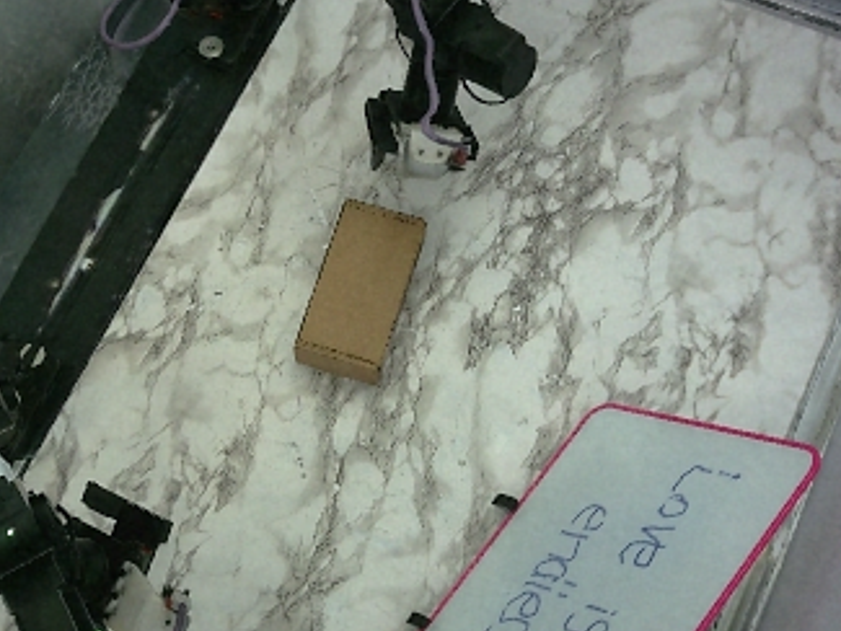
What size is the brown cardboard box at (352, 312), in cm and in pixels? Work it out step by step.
Real span ~ 19.0 cm
Edge pixels: (333, 374), (385, 209)
Span in pixels = sqrt((385 - 333)**2 + (374 - 209)**2) = 173 px
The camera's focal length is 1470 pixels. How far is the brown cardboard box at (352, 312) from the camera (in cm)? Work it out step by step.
Depth = focal length * real span / span in pixels = 1470 * 19.0 / 173 = 161.4 cm
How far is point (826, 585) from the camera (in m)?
1.208
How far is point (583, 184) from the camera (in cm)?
164.8
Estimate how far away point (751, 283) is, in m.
1.585
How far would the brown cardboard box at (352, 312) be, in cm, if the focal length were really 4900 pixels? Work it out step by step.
Depth = focal length * real span / span in pixels = 4900 * 19.0 / 173 = 538.2 cm
